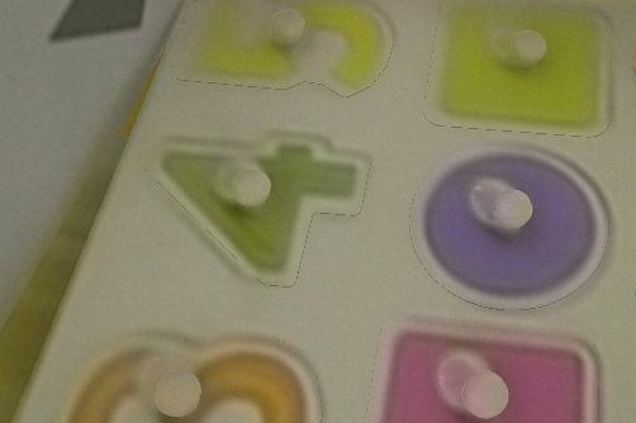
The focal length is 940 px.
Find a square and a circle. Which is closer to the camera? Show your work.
Square: pixel (490, 50), depth ~ 29.0 cm
Circle: pixel (549, 229), depth ~ 24.8 cm
Depths: 24.8 < 29.0
Answer: circle
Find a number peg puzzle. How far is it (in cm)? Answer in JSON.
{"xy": [216, 294], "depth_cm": 24.1}
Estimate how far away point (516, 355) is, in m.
0.227
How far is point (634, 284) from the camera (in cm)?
23.7
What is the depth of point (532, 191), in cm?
25.6
